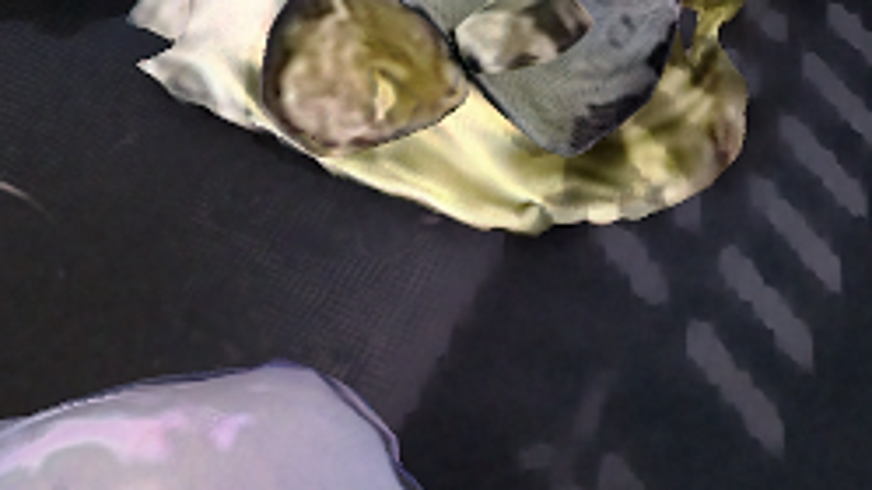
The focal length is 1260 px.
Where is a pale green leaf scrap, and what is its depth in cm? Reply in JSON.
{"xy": [548, 29], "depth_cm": 32.6}
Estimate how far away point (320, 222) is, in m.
0.32
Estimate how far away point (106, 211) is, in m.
0.31
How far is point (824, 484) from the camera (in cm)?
29.3
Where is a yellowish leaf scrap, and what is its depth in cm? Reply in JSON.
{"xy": [355, 71], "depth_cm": 31.3}
